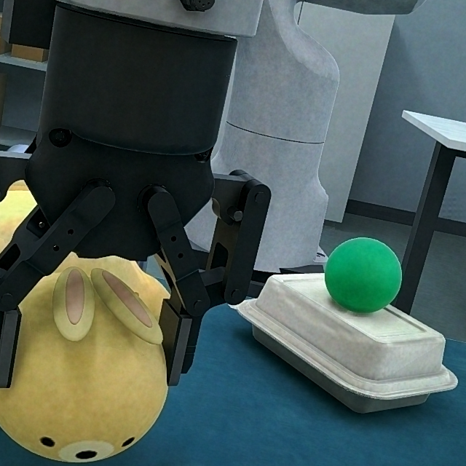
How much is the width of the green ball at <351, 285>? -> Looks like 61 mm.
